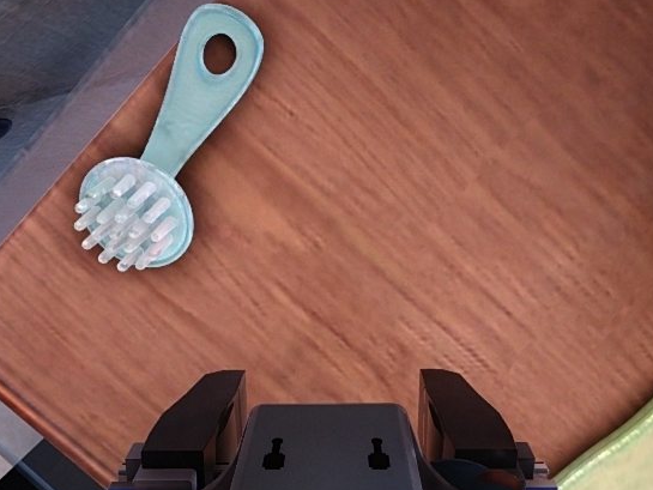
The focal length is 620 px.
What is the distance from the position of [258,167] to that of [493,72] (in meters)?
0.09

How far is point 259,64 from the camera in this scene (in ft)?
0.70

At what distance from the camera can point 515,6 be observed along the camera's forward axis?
0.21 metres

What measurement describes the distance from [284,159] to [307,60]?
3.6 cm

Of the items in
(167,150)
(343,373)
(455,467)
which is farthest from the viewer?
(343,373)

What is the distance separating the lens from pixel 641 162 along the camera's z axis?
0.22 m

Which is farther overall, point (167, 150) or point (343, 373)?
point (343, 373)

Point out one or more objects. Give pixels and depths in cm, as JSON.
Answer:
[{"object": "teal brush", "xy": [134, 233], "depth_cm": 20.1}]

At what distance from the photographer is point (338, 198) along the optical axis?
225 mm

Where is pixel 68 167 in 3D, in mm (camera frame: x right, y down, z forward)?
(-94, -29, 228)

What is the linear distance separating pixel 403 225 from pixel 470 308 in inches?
1.57

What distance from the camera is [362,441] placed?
100 millimetres

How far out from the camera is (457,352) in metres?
0.23

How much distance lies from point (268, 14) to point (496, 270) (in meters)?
0.12

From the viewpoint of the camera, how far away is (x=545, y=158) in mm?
219

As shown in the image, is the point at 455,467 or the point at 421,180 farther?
the point at 421,180

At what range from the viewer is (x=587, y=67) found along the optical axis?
0.701 ft

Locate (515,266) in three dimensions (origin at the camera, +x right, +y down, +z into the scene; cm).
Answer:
(7.0, 0.8, 22.6)
